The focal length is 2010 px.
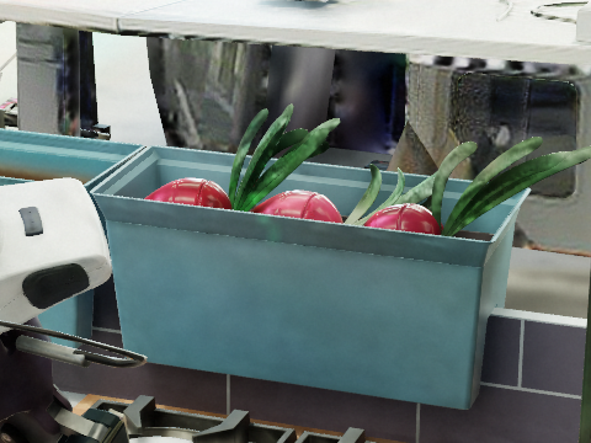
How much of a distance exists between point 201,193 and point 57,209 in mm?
293

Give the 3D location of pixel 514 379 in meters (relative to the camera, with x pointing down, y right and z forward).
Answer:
(0.099, 0.136, 1.256)

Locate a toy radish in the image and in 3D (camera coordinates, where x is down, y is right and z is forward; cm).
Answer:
[209,193], at (-1.8, -5.4, 127.3)

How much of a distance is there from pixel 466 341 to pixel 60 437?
0.919 ft

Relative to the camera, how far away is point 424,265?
120.6 cm

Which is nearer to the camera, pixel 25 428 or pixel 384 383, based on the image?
pixel 25 428

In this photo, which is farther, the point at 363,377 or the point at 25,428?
the point at 363,377

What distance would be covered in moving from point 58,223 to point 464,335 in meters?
0.331

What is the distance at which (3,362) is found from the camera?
3.235 ft

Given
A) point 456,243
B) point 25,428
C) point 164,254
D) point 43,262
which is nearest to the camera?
point 43,262

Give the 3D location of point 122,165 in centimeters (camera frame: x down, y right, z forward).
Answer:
(-3.7, -11.4, 132.7)

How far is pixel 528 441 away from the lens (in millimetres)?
1265

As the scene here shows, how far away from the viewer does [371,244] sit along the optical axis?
1.210 meters

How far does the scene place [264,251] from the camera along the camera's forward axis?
4.066ft

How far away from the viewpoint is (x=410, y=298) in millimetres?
1219

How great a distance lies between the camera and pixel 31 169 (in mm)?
1375

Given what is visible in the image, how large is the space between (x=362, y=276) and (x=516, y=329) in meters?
0.104

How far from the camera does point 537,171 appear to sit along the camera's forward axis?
120.8 centimetres
